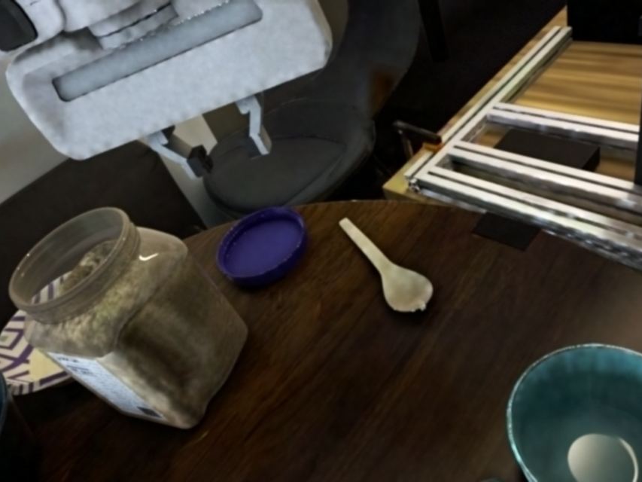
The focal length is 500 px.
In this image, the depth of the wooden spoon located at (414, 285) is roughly 0.411 m.
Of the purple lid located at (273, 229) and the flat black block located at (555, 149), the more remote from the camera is the flat black block.
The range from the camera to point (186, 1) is 0.283 m.
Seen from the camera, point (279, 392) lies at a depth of 0.390 m.
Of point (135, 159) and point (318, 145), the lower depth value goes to point (135, 159).
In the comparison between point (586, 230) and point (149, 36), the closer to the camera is point (149, 36).
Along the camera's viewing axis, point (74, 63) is 0.307 m out.
